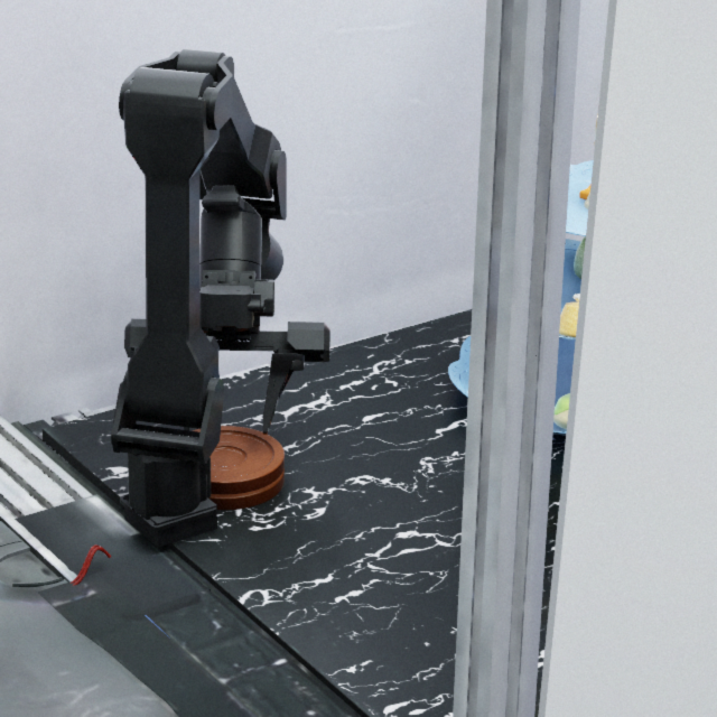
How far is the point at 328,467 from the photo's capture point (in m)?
2.384

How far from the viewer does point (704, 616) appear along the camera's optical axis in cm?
132.8

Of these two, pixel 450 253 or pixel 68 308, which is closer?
pixel 68 308

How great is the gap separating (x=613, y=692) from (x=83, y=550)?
40.53 inches

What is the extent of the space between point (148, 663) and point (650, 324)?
3.215ft

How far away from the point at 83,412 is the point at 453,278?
47.4 centimetres

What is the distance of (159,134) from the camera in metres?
2.123

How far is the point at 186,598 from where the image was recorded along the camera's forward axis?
2.180m

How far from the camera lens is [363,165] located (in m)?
2.640

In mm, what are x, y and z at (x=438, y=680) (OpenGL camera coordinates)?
(65, -260, -2067)

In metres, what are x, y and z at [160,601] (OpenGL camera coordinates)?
(-0.168, -0.206, -2.176)

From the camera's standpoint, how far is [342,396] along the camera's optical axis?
251.6 centimetres

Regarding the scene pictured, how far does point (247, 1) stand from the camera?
2.490 meters

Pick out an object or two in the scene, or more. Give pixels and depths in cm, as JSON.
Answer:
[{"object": "brown coaster", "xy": [252, 499], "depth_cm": 231.0}]

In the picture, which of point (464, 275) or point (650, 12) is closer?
point (650, 12)

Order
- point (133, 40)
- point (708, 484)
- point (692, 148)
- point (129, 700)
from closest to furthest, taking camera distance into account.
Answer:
point (692, 148), point (708, 484), point (129, 700), point (133, 40)

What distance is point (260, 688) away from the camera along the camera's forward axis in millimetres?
2060

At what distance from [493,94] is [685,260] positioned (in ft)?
0.446
